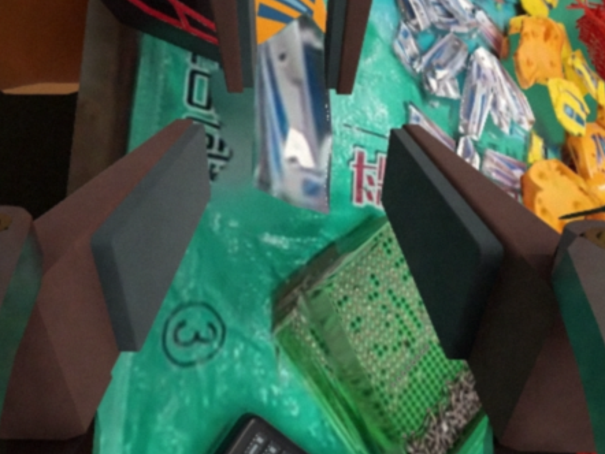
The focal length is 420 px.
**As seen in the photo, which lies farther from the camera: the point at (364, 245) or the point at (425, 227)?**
The point at (364, 245)

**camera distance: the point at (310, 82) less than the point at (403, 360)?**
Yes

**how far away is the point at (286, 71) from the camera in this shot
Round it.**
~5 inches

